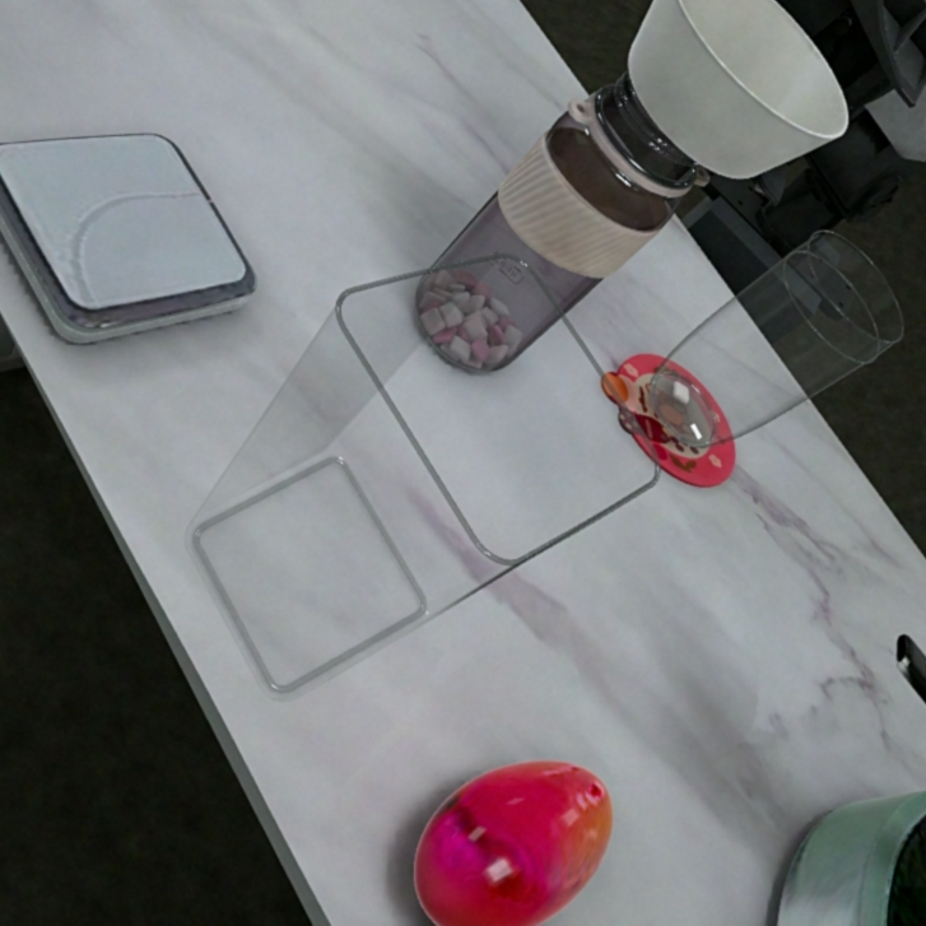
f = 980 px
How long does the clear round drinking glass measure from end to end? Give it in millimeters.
171 mm
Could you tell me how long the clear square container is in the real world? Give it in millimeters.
202 mm
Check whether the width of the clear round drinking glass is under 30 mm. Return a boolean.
false
